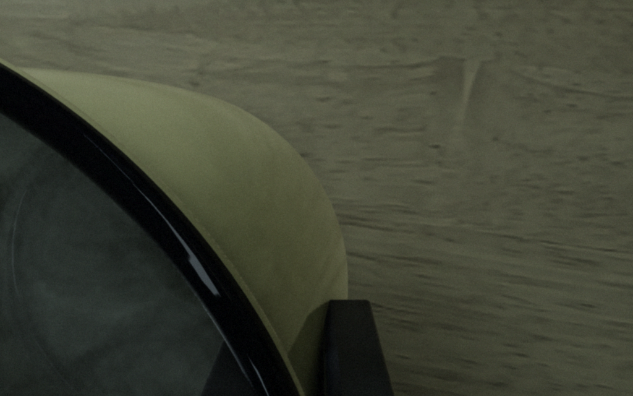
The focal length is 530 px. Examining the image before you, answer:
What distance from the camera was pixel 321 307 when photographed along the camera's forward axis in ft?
0.235

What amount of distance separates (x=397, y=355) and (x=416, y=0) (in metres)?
0.111

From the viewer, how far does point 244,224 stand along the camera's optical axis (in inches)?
2.33

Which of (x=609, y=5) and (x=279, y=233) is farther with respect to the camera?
(x=609, y=5)

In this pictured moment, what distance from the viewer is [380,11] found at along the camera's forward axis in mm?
158

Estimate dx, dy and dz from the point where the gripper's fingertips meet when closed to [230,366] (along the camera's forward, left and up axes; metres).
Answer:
(-0.025, 0.007, 0.006)

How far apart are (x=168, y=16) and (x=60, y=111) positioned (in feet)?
0.473

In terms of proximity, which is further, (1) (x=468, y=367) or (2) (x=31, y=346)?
(1) (x=468, y=367)

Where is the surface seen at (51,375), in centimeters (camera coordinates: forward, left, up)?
(12.8, 6.3, -4.2)

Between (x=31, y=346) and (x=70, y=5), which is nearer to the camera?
(x=31, y=346)

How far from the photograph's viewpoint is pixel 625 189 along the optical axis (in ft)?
0.511

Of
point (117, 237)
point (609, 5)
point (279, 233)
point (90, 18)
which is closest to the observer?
point (279, 233)

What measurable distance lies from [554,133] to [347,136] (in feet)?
0.200

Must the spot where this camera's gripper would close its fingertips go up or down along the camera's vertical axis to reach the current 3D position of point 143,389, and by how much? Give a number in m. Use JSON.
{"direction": "down", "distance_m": 0.021}

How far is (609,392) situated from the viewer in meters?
0.167

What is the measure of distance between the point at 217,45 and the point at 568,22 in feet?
0.340

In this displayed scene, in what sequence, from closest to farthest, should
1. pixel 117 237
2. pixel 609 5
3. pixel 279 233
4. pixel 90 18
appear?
pixel 279 233 → pixel 117 237 → pixel 609 5 → pixel 90 18

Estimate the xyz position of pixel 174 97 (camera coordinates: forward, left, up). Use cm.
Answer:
(8.1, 2.2, 1.5)

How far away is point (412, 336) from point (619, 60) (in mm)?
103

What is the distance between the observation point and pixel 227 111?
0.095 m

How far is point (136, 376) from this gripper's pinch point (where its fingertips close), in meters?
0.063

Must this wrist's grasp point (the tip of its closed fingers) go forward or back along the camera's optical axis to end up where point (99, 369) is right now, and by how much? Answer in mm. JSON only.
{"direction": "forward", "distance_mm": 46}

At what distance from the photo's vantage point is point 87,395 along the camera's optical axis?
0.422 ft

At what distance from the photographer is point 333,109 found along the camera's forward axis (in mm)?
166

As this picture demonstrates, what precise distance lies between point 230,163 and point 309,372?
0.028 metres

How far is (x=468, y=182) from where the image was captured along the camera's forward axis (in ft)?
0.534

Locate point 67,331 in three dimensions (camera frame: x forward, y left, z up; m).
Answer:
(0.128, 0.059, -0.032)
